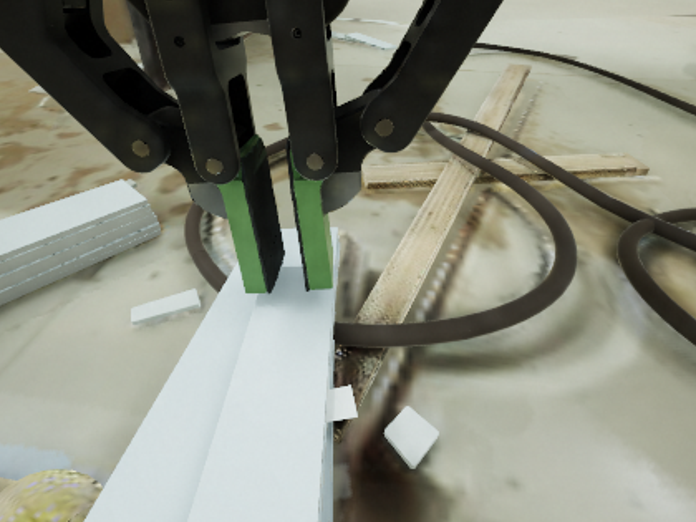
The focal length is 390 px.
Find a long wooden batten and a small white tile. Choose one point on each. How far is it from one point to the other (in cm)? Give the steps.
Long wooden batten: at (446, 196), depth: about 20.2 cm
Small white tile: at (408, 435), depth: about 11.3 cm
Difference across the image: about 8.5 cm
Depth difference = 20.2 - 11.3 = 8.9 cm
Distance = sqrt(difference across the image^2 + depth difference^2) = sqrt(8.5^2 + 8.9^2) = 12.3 cm
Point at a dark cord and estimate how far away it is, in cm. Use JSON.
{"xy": [474, 325], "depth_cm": 11.9}
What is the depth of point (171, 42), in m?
0.086
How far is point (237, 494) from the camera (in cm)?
7.8
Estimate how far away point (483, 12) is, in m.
0.085
